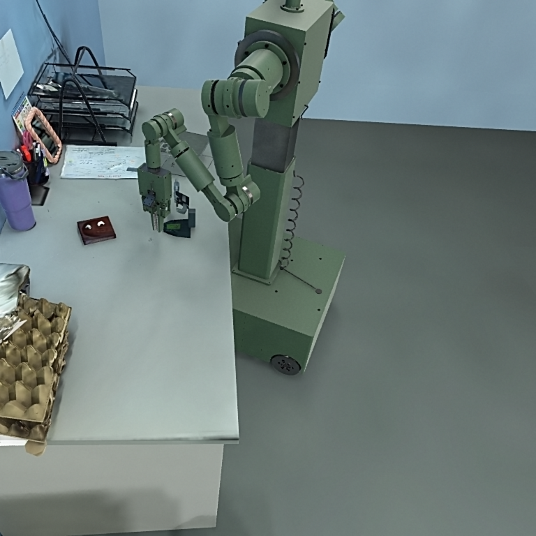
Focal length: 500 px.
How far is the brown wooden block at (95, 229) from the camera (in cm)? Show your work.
Real size ≈ 10.2 cm
Edges: (80, 233), (112, 226)
Size in the image = sqrt((112 - 80)^2 + (233 - 226)^2) = 33 px
Depth = focal length * real size / size in the image = 500 * 10.2 / 33 = 154.5 cm
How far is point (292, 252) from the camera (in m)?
2.267
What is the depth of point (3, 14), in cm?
160.3
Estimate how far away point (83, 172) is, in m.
1.859
